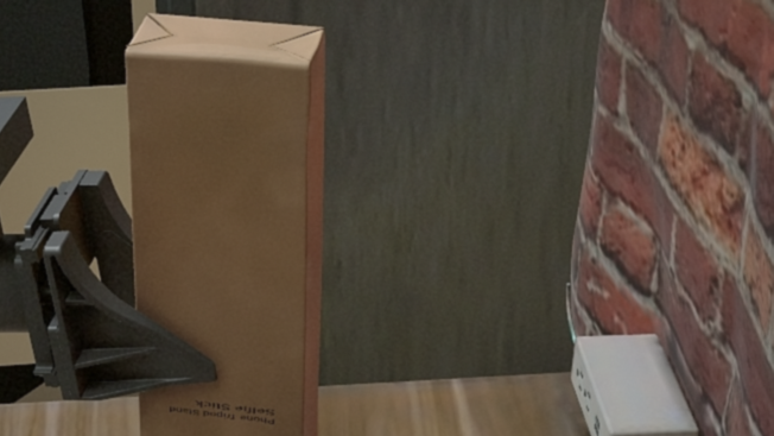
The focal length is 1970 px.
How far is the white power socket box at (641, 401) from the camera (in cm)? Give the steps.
Actual size ~ 8.2 cm
Opposite edges: (585, 421), (679, 388)
Size in the image = sqrt((679 - 585)**2 + (421 - 388)**2) = 100 px
Depth = focal length * actual size / size in the image = 1970 * 8.2 / 100 = 161.5 cm
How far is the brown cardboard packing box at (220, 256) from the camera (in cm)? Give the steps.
Actual size ~ 10.5 cm
Opposite edges: (133, 256), (321, 258)
Size in the image = sqrt((321 - 133)**2 + (258 - 256)**2) = 188 px
Depth = focal length * actual size / size in the image = 1970 * 10.5 / 188 = 110.0 cm
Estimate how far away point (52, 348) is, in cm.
109.9
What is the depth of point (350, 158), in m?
2.895
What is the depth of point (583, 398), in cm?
163.4
